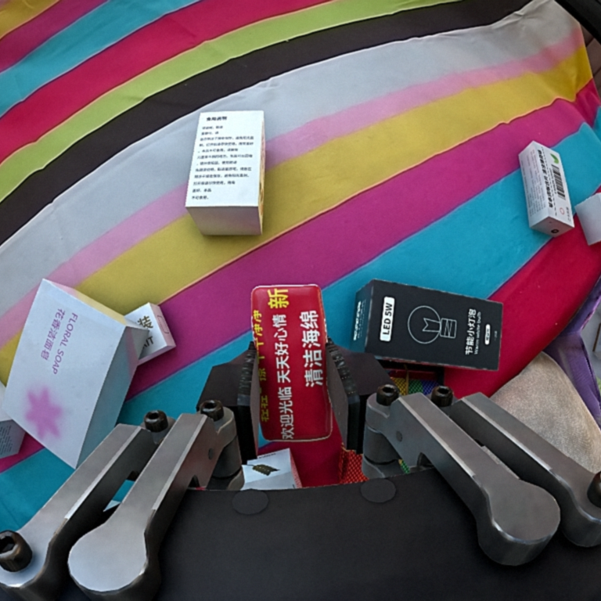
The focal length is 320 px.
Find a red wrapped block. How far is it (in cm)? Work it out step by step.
Position in the image: (300, 394)
Edges: (285, 284), (298, 441)
Span in the image = sqrt((298 - 285)^2 + (441 - 284)^2) = 158 px
Physical span: about 5.8 cm
Distance = focal length * physical span / span in the image = 320 * 5.8 / 158 = 11.7 cm
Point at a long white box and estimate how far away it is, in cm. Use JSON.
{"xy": [0, 432], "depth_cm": 15.6}
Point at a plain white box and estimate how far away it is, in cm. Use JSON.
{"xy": [592, 214], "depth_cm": 17.5}
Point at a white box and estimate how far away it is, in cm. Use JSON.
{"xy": [217, 159], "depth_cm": 16.6}
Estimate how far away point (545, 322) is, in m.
0.183
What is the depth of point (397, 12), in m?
0.237
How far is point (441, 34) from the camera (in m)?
0.233
